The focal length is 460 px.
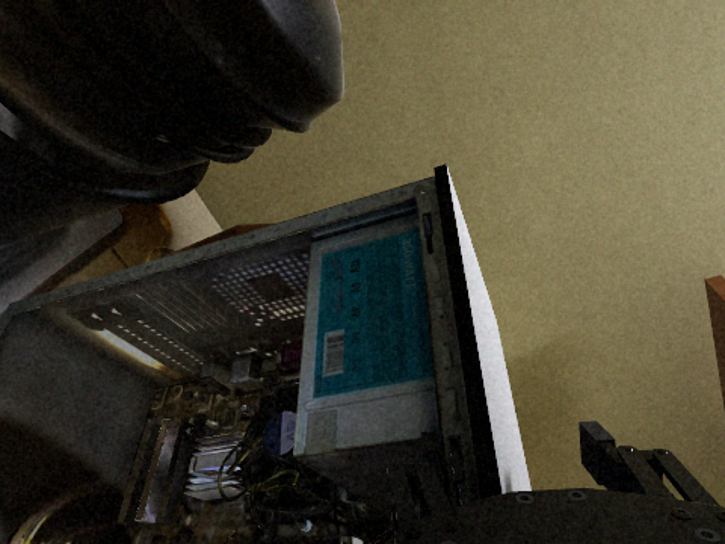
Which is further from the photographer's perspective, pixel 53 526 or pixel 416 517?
pixel 53 526

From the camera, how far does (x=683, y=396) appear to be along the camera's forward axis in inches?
29.77

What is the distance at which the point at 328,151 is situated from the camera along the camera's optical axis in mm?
621

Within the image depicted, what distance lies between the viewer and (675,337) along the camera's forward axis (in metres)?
0.697

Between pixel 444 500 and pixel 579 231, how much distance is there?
1.896ft

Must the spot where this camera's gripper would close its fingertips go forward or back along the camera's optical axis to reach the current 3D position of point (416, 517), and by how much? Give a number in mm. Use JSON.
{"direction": "back", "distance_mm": 53}

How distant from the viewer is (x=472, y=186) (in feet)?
2.026

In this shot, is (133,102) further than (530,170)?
No

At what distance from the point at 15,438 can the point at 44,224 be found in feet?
0.528

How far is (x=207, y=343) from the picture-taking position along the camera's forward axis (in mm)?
420

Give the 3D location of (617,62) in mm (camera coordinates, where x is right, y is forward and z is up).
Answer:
(294, 516, 241)

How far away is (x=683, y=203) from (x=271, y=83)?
0.588m

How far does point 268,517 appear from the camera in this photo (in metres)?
0.353

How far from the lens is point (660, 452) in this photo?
0.152 metres

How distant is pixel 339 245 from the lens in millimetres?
281

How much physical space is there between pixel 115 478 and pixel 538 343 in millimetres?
609

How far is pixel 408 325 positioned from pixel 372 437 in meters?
0.056

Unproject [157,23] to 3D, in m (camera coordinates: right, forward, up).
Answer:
(-0.090, 0.204, 0.110)

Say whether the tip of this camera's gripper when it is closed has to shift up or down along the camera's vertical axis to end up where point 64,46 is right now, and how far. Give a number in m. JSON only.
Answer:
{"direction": "up", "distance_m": 0.177}

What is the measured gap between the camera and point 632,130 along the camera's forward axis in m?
0.551

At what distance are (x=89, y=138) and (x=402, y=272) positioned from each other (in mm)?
191

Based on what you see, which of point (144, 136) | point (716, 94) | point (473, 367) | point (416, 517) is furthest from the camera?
point (716, 94)

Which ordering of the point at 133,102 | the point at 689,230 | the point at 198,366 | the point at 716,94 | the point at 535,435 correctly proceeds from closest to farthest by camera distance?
the point at 133,102, the point at 198,366, the point at 716,94, the point at 689,230, the point at 535,435

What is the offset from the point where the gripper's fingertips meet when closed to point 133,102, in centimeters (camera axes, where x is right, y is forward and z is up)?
(-17.5, 4.4, 15.7)

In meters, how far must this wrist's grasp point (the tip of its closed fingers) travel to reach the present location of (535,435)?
0.758

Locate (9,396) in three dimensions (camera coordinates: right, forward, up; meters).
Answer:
(-0.264, 0.350, -0.093)
